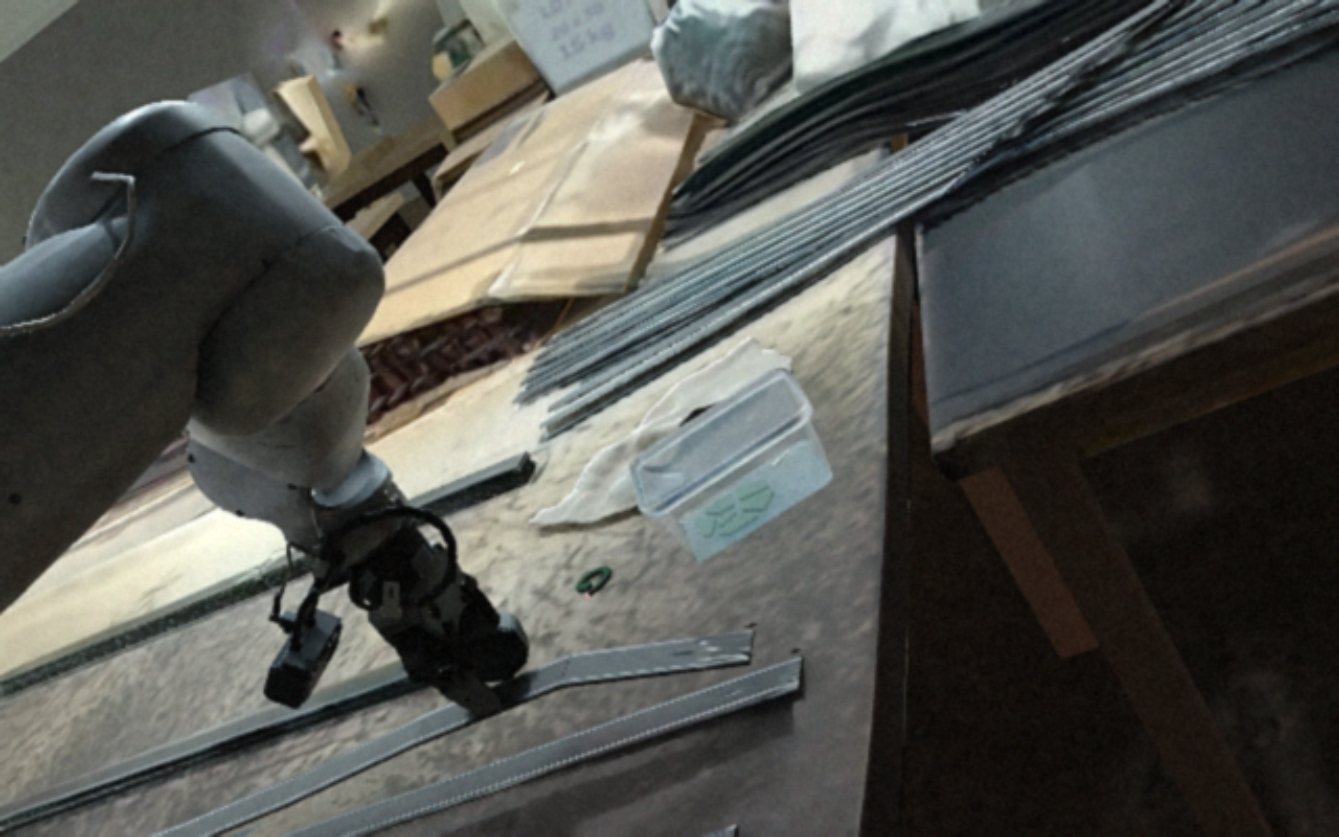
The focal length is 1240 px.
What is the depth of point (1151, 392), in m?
1.00
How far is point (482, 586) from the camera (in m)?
1.29
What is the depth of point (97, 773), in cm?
139.9
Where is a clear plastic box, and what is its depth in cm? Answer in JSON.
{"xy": [775, 473], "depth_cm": 104.9}
